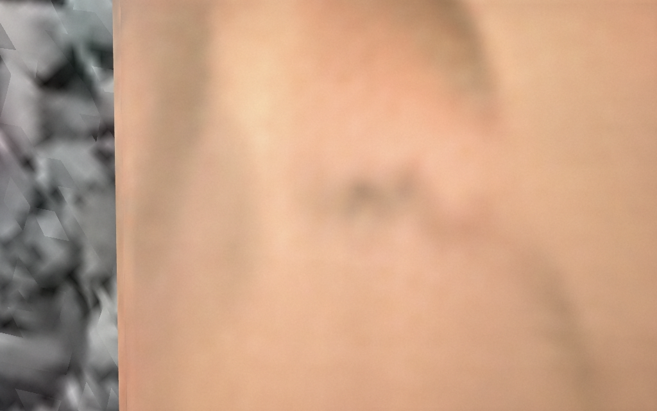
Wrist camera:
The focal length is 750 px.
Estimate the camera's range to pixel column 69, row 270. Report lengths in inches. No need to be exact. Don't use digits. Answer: Eight inches
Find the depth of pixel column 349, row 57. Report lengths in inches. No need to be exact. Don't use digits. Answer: Two inches
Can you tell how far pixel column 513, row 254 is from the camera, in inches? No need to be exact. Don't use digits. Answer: Two inches
